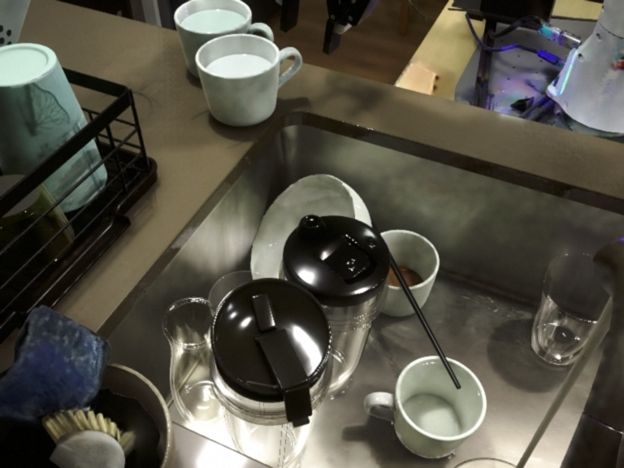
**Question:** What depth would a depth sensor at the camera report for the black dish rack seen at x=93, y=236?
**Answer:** Approx. 592 mm

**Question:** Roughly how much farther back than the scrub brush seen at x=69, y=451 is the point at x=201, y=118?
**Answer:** Approx. 349 mm

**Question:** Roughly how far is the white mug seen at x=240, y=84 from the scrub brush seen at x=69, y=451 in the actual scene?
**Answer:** Approx. 410 mm

